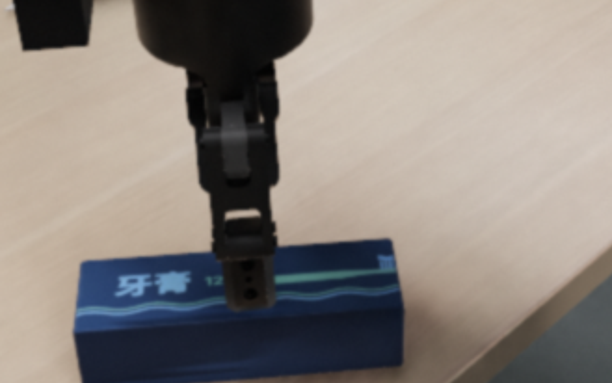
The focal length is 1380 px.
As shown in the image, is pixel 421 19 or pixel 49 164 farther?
pixel 421 19

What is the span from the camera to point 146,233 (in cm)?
77.3

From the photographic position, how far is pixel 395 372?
678 millimetres

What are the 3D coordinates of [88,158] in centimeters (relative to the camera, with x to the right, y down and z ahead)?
(-12.9, -2.0, 83.2)

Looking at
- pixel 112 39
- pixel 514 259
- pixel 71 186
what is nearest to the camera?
pixel 514 259

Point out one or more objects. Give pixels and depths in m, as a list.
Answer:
- dark blue box (185, 328): 0.654 m

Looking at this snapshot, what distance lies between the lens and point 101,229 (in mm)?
777

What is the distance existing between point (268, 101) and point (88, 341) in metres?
0.15

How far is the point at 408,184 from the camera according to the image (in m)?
0.80

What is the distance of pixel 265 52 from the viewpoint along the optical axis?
22.04 inches

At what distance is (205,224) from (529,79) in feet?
0.81

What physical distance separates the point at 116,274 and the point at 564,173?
27.6cm

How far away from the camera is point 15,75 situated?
2.985 feet

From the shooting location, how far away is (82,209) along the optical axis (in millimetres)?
793

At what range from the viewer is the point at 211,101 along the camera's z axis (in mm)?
567

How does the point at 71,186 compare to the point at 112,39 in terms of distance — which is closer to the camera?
the point at 71,186

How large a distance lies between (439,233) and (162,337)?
0.598 ft

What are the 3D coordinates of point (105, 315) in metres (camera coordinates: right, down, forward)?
(-0.094, 0.058, 0.659)
